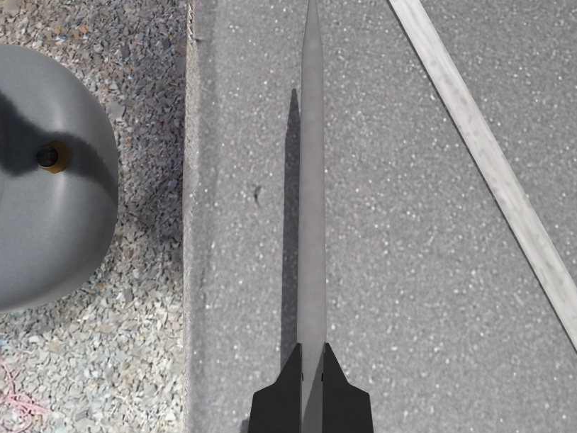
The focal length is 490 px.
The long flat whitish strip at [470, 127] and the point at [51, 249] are 0.908 m apart.
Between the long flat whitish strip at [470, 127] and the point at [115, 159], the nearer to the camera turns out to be the long flat whitish strip at [470, 127].
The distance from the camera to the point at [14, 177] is 0.962 m.
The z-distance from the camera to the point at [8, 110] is 0.985 m.
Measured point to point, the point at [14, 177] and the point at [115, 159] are 0.234 m apart.
